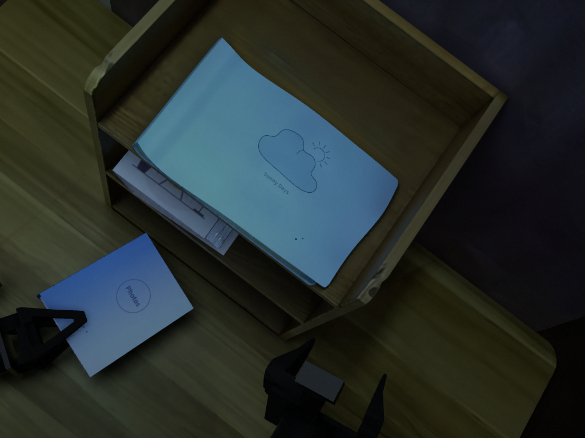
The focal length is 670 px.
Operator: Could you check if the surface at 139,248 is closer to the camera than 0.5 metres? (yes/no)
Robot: No.
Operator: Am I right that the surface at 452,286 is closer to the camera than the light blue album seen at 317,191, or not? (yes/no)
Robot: No.
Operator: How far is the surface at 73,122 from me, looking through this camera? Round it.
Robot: Approx. 1.01 metres.
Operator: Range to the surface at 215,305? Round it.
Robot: Approx. 0.98 metres.
